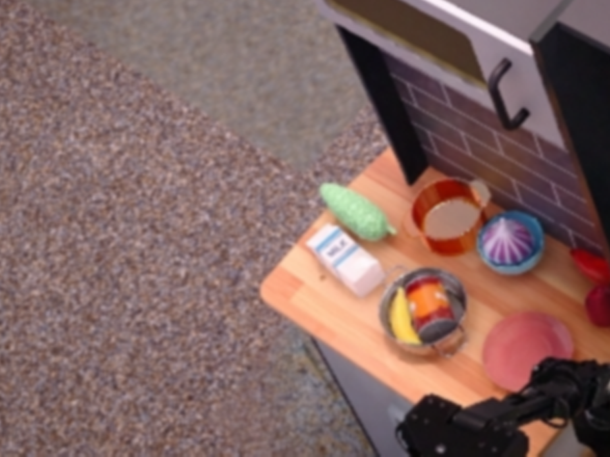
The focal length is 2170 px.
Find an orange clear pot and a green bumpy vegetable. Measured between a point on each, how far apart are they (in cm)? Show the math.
Orange clear pot: pixel (448, 228), depth: about 243.6 cm
Green bumpy vegetable: pixel (348, 201), depth: about 245.8 cm
Gap across the image: about 11.5 cm
Depth gap = 245.8 - 243.6 = 2.2 cm
Straight-line distance = sqrt(gap across the image^2 + depth gap^2) = sqrt(11.5^2 + 2.2^2) = 11.7 cm
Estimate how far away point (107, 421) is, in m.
3.074
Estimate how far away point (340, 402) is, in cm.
296.9
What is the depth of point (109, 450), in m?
3.044
